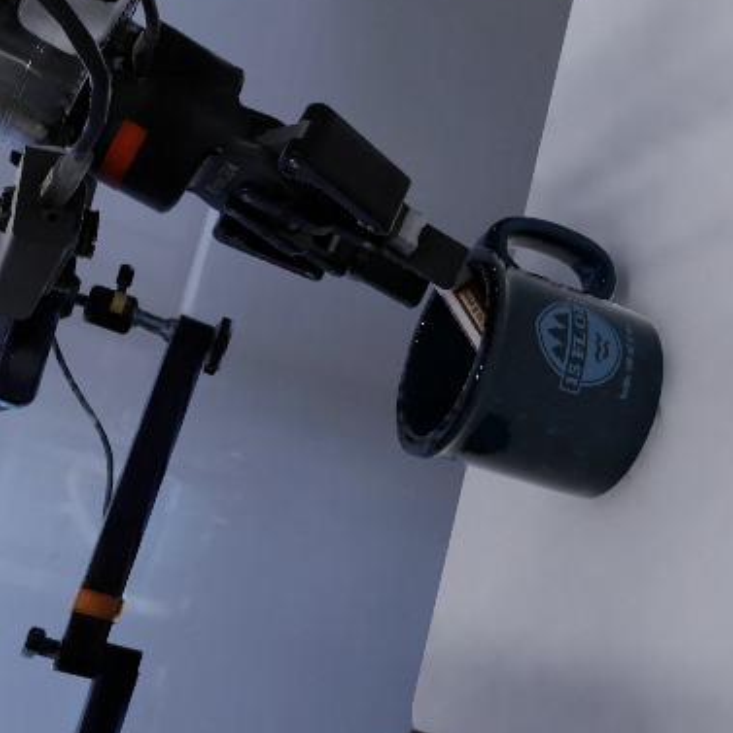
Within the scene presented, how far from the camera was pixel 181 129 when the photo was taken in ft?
1.695

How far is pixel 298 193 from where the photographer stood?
0.540 metres

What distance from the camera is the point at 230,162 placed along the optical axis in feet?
1.756

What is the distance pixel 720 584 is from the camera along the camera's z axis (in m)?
0.477

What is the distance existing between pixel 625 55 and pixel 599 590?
32.9cm

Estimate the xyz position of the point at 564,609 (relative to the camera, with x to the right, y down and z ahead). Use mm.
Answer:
(94, 115, 587)

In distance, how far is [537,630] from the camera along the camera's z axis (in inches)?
23.85

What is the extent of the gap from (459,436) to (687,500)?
0.102 m

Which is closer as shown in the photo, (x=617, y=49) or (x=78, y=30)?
(x=78, y=30)

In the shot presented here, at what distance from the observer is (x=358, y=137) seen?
0.514m

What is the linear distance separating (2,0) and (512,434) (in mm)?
278

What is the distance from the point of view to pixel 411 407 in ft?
1.993

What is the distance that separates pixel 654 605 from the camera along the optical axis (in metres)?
0.516

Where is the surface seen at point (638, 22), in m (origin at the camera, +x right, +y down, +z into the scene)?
(0.160, -0.203, 0.713)

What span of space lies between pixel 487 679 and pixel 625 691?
13.4 cm

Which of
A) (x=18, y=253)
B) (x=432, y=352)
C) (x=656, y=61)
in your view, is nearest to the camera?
(x=18, y=253)

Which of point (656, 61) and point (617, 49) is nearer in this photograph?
point (656, 61)
